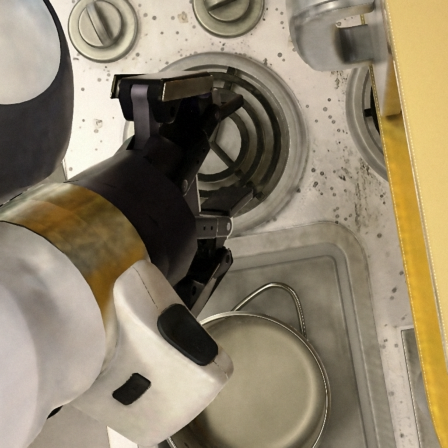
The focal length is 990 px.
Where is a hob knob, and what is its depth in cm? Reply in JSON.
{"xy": [97, 27], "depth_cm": 72.4}
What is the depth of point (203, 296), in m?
0.56
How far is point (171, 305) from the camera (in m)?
0.44
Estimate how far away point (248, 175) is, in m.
0.71
